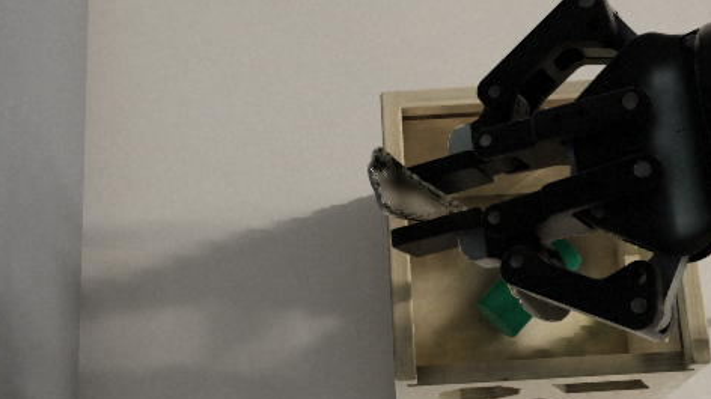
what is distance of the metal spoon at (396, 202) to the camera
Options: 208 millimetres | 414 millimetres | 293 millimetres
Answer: 414 millimetres
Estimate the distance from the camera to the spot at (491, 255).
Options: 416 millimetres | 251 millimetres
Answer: 416 millimetres
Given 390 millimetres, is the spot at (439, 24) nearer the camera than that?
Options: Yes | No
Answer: No
